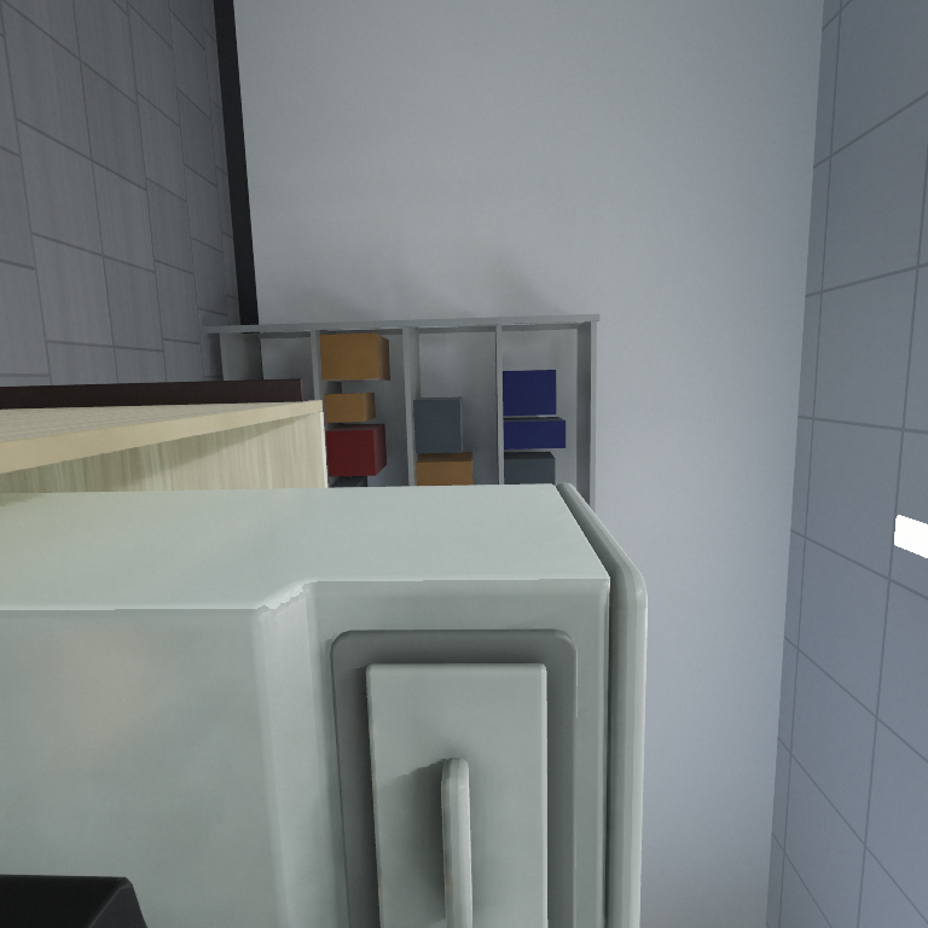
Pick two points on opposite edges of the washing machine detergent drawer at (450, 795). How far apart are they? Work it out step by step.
Real span ≈ 4.9 cm
Opposite edges: (373, 795), (547, 795)
Span in the image = 547 - 373 = 174 px
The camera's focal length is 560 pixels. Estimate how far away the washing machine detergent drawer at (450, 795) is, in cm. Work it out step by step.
Distance = focal length · real span / span in the image = 560 · 4.9 / 174 = 15.8 cm
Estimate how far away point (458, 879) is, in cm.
14.8
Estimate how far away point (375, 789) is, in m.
0.158
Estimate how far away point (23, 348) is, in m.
1.578
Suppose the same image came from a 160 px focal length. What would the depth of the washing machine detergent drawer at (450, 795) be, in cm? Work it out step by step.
Distance = focal length · real span / span in the image = 160 · 4.9 / 174 = 4.5 cm
